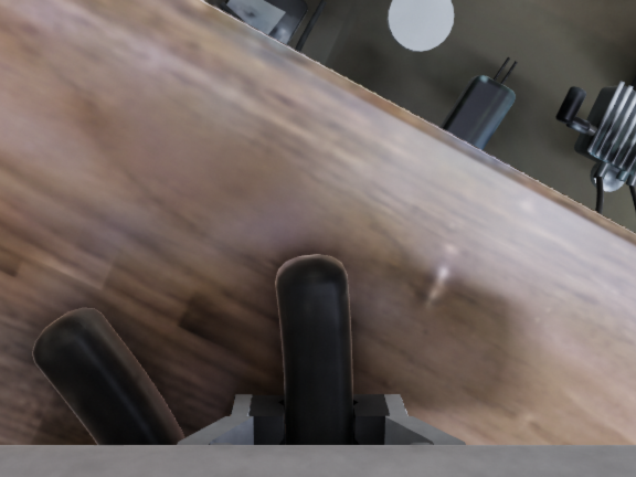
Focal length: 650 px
> Tell me the distance from the camera to the black grip trainer at (x=314, y=313). Measure in millimeters.
About 172 mm
> I need to know which of the spot at (x=341, y=428) and the spot at (x=452, y=86) is farther from the camera.
The spot at (x=452, y=86)
> When you look at this picture and think about how far things are from the camera, which would you say is nearer, the spot at (x=426, y=452) or the spot at (x=148, y=278)?
The spot at (x=426, y=452)
> Depth to the spot at (x=500, y=129), please. Measure in millimeters.
About 1057 mm
> Depth estimate for the spot at (x=615, y=435), please. Measure in millimeters.
About 213 mm
> Does the spot at (x=282, y=286) fall at a range of less than 300 mm from the camera?
Yes
> What's the spatial distance between the spot at (x=426, y=452) and the black grip trainer at (x=314, y=313) in millimeters?
About 48 mm
